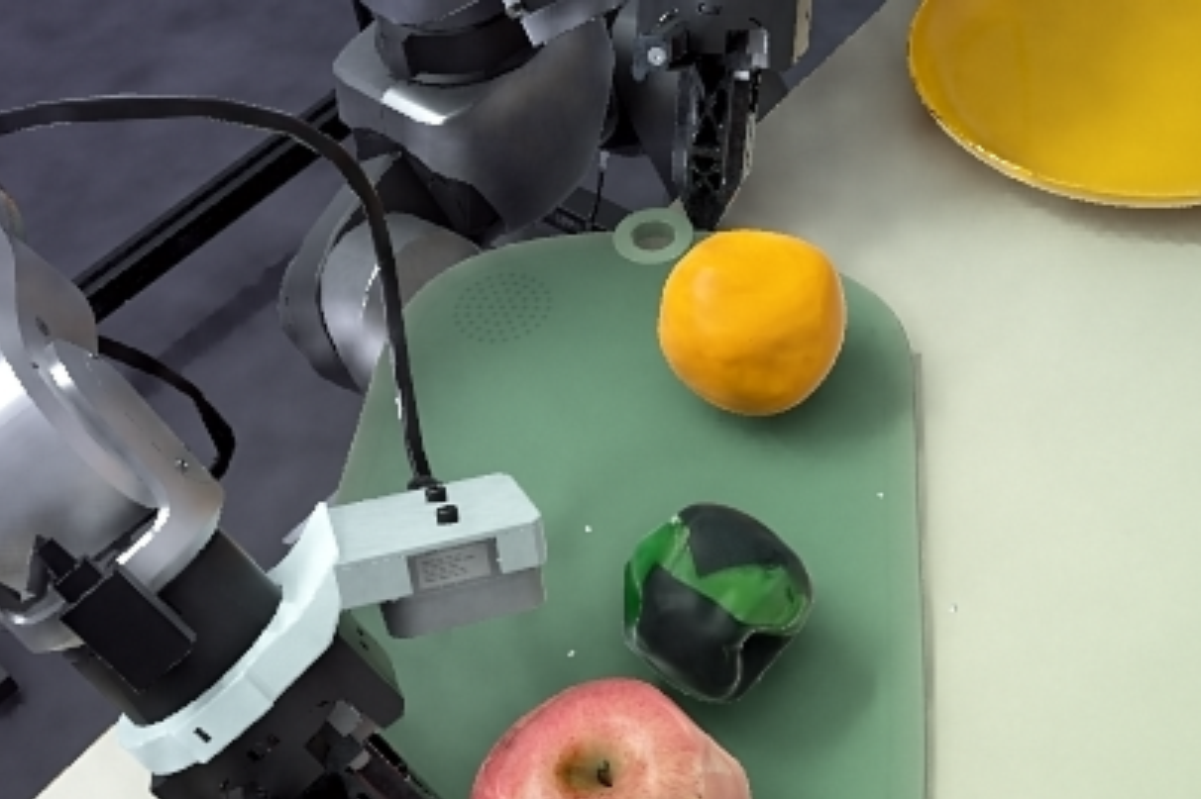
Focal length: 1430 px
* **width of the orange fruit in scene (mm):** 64
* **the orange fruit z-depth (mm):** 484
